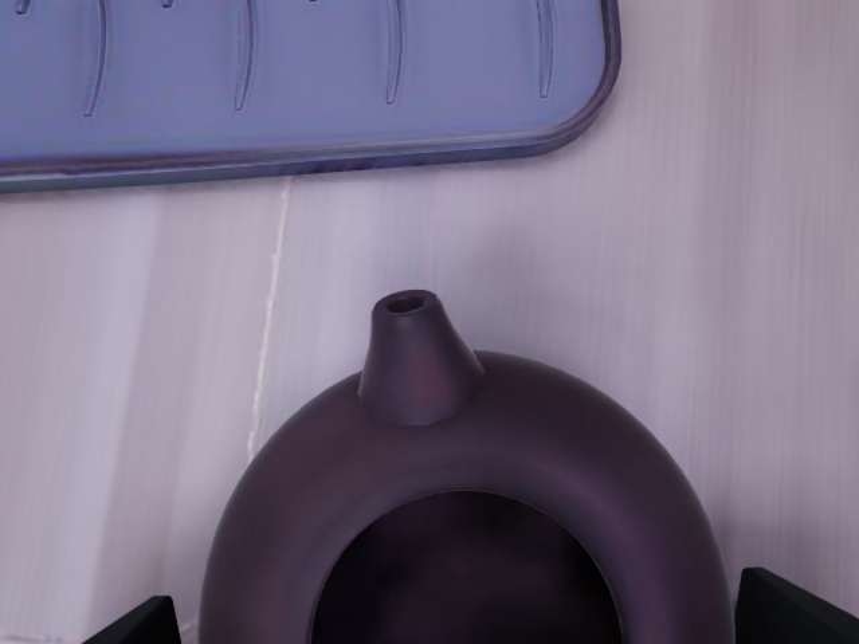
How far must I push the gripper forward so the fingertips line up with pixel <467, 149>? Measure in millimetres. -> 58 millimetres
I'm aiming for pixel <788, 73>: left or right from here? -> right
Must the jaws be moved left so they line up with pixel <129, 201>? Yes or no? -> yes
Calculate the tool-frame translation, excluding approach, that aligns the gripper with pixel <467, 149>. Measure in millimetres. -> 4 millimetres to the right, 66 millimetres up
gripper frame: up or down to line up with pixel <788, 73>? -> up
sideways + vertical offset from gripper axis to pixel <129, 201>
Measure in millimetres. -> 69 millimetres to the left, 54 millimetres up
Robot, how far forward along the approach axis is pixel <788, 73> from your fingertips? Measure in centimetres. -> 7 centimetres
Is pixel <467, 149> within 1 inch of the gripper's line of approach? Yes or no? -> no
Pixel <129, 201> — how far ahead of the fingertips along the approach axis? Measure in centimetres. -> 6 centimetres
